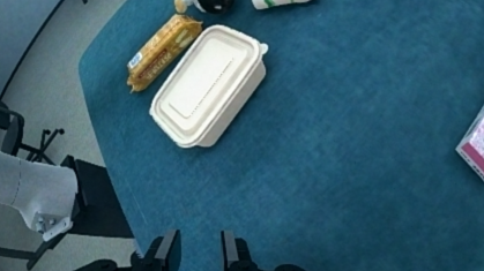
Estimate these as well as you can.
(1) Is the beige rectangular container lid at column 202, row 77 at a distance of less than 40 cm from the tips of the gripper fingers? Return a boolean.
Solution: true
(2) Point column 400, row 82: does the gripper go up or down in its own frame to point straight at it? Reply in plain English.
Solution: In the tool frame, pointing straight at point column 400, row 82 requires the gripper to move up.
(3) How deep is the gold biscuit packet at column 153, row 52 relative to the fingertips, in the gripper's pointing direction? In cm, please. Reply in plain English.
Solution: Moving straight along its axis, the tool tip reaches the level of the gold biscuit packet at column 153, row 52 after 35.1 cm.
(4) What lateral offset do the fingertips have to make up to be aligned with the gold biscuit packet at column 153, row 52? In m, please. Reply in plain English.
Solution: Laterally, the gold biscuit packet at column 153, row 52 lies away from the gripper tips by 0.113 m left.
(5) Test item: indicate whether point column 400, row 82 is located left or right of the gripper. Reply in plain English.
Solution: From the hand's current position, point column 400, row 82 is to the right.
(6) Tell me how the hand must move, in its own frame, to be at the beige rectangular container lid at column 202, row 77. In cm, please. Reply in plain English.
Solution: In the end effector's frame, the offset from the fingertips to the beige rectangular container lid at column 202, row 77 is 1.0 cm left, 13.0 cm up and 24.1 cm forward.
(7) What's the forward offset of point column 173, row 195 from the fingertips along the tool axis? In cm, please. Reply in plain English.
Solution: The remaining forward travel before the fingers are even with point column 173, row 195 is 26.6 cm.
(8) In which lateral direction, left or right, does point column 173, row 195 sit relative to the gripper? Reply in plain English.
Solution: With respect to the fingers, point column 173, row 195 is located on the left.
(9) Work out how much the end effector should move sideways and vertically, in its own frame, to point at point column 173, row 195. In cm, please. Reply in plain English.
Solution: The alignment correction needed for point column 173, row 195 in gripper coordinates is 5.8 cm left and 5.3 cm down.
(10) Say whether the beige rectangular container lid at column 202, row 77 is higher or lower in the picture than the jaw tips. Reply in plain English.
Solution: In the picture, the beige rectangular container lid at column 202, row 77 appears higher than the jaw tips.
